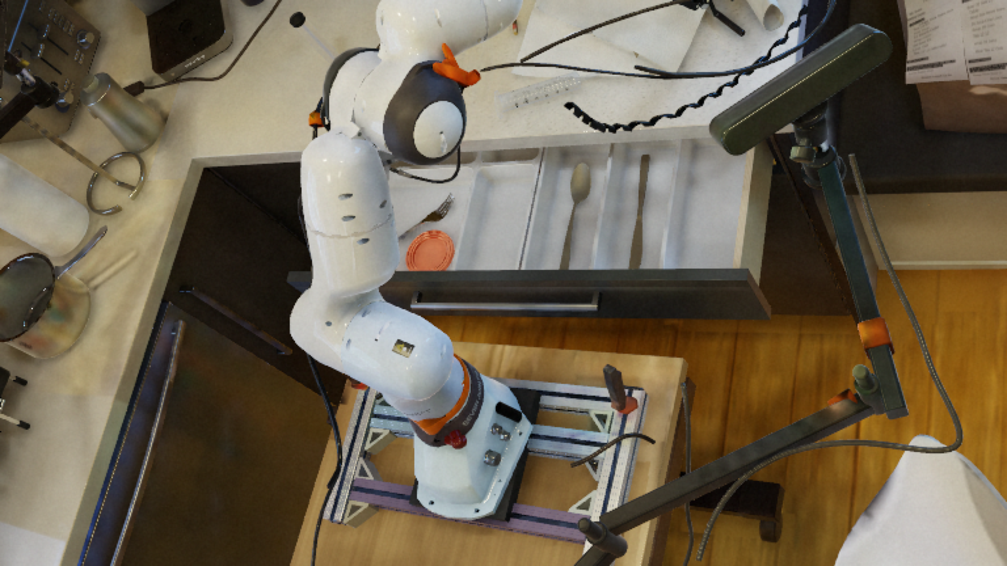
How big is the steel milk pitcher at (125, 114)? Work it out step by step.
Physical span ≈ 17.5 cm
Endpoints: (86, 75), (154, 144)
Span in the image = √((154 − 86)² + (144 − 75)²) = 97 px
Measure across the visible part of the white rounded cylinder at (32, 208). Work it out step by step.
Physical span ≈ 11.6 cm
Endpoints: (15, 237), (49, 183)
Span in the image = √((49 − 15)² + (237 − 183)²) = 64 px
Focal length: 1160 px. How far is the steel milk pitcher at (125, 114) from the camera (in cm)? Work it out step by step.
Distance from the camera = focal length × physical span ÷ span in the image = 1160 × 17.5 ÷ 97 = 209.3 cm
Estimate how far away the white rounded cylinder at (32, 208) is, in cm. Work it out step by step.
Distance from the camera = focal length × physical span ÷ span in the image = 1160 × 11.6 ÷ 64 = 210.2 cm
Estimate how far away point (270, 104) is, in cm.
214.7
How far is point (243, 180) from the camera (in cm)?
228.0
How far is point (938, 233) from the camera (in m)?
2.26
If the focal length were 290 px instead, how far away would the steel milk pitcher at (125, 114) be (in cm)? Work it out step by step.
Distance from the camera = focal length × physical span ÷ span in the image = 290 × 17.5 ÷ 97 = 52.3 cm
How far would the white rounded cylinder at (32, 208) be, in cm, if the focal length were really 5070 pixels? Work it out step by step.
Distance from the camera = focal length × physical span ÷ span in the image = 5070 × 11.6 ÷ 64 = 918.9 cm
